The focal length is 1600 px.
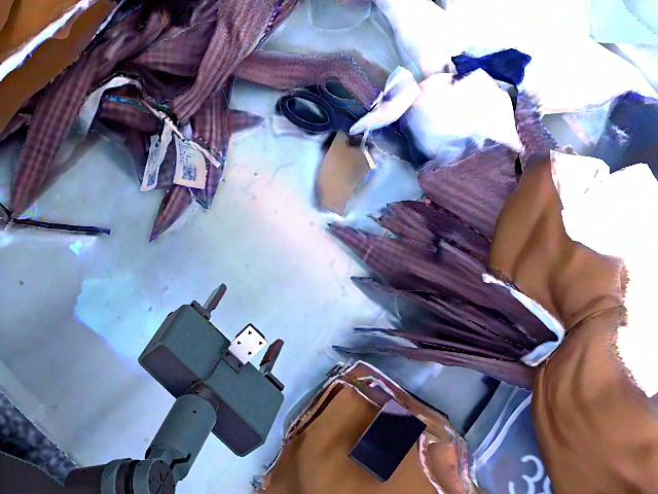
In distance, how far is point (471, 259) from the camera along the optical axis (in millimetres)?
1837

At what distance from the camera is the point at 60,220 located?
1916 mm

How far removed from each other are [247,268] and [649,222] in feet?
1.596

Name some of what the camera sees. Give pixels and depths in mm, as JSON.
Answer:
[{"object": "mauve plaid fabric strip", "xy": [122, 36], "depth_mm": 1913}, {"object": "deep blue scrap", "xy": [496, 66], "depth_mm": 1957}, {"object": "dark navy scissors", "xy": [341, 125], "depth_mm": 1954}, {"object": "white label", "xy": [195, 165], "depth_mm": 1915}, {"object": "tan scrap", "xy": [345, 175], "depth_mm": 1941}, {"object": "small black box", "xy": [392, 443], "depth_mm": 1772}]

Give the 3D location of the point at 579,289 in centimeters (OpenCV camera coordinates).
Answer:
(27.0, 4.6, 172.9)

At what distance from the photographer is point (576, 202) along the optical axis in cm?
174.0

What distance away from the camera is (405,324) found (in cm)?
190.0

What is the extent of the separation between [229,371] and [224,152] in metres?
0.354

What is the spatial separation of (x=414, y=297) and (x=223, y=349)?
0.941 feet

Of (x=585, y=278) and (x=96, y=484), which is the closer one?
(x=96, y=484)

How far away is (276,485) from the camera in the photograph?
6.043ft

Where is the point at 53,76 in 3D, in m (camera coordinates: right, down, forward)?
(-0.322, -0.199, 1.879)

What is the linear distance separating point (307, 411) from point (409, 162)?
335 millimetres

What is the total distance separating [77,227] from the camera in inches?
75.17

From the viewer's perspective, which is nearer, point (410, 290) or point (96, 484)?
point (96, 484)

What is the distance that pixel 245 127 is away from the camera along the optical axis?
1.956 metres

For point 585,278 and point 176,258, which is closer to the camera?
point 585,278

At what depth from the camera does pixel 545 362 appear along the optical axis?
176.7 centimetres
